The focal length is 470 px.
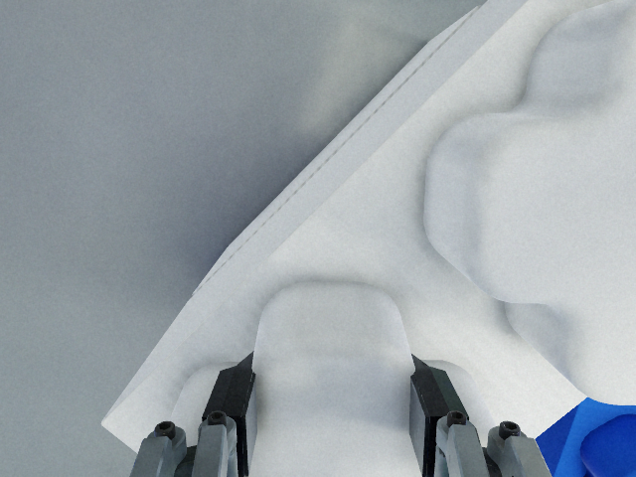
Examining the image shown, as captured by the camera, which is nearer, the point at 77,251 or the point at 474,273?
the point at 474,273

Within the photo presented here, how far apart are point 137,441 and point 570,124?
21.9 centimetres

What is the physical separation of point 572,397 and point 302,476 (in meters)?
0.133

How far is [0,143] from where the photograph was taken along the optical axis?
487 mm

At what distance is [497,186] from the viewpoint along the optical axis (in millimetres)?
138

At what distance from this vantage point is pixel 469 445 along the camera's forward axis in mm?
109

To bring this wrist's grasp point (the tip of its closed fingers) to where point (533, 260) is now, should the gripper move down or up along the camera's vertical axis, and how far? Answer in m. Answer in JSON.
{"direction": "up", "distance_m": 0.039}

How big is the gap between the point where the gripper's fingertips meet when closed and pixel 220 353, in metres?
0.051

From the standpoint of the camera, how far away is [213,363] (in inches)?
8.27

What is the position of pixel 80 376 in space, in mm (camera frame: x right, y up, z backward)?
(-279, -162, -553)

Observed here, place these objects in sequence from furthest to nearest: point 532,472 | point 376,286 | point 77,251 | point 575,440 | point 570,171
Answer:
point 77,251, point 575,440, point 376,286, point 570,171, point 532,472

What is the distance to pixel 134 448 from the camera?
0.721ft

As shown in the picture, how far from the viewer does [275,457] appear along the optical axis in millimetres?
160

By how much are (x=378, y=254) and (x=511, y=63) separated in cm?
9.0

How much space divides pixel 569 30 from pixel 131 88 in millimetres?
425

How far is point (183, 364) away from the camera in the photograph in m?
0.210

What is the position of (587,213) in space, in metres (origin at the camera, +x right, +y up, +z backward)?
(0.080, 0.008, -0.140)

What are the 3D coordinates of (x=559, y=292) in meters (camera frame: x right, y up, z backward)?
(0.075, -0.017, -0.146)

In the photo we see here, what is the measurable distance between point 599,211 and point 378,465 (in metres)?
0.108

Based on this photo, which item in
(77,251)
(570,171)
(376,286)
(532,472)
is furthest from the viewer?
(77,251)

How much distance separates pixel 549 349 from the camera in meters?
0.168

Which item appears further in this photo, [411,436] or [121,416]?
[121,416]

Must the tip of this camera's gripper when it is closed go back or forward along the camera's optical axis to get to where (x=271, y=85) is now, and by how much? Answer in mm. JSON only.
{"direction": "forward", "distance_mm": 280}

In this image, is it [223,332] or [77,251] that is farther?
[77,251]

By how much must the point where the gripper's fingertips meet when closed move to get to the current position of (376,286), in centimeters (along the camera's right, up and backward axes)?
(2.0, 2.5, -0.7)

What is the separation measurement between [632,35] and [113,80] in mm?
461

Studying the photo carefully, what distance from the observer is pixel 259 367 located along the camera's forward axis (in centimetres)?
15.5
